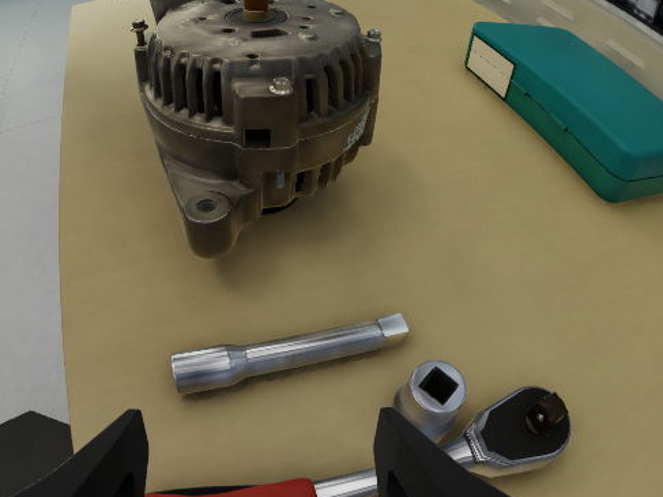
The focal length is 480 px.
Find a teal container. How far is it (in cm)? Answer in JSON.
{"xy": [560, 98], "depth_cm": 35.1}
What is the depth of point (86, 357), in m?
0.253
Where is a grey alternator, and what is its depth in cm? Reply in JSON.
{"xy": [232, 199], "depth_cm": 24.6}
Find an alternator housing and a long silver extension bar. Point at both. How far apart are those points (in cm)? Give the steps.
Alternator housing: at (308, 37), depth ≈ 21.9 cm
Long silver extension bar: at (245, 361), depth ≈ 23.2 cm
Gap in the image plane ≈ 16.3 cm
Depth gap = 23.2 - 21.9 = 1.3 cm
Total distance = √(gap in the image plane² + depth gap²) = √(16.3² + 1.3²) = 16.4 cm
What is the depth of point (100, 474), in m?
0.078
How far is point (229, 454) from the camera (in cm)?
21.9
